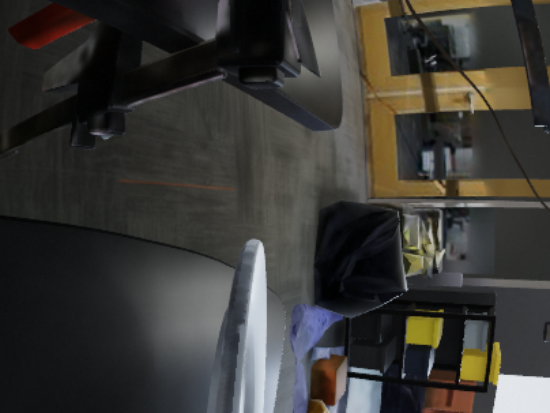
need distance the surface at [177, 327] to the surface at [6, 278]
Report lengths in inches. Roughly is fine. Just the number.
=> 5
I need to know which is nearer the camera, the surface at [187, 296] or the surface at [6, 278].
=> surface at [6, 278]
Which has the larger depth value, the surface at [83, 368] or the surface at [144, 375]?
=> surface at [144, 375]
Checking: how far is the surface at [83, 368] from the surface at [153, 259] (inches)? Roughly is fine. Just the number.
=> 3
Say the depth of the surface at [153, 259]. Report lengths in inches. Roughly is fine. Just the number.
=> 10
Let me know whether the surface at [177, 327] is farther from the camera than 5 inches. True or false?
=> true
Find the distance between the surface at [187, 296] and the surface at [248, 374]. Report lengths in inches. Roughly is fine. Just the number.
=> 3
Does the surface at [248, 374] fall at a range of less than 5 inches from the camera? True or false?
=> false
